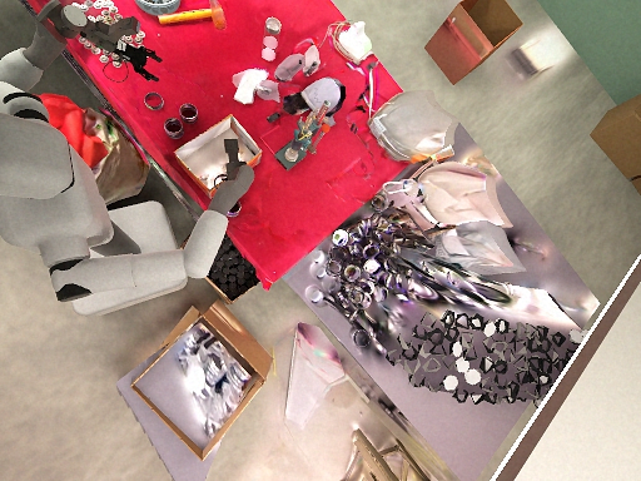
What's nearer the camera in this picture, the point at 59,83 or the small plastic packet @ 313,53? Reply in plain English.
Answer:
The closer one is the small plastic packet @ 313,53.
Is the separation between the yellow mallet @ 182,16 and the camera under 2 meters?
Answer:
Yep.
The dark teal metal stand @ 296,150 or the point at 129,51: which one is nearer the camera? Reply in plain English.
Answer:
Looks like the point at 129,51.
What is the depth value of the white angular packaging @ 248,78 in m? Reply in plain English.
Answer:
Estimated at 1.63 meters.
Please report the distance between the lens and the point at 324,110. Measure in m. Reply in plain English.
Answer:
It's about 1.38 meters away.
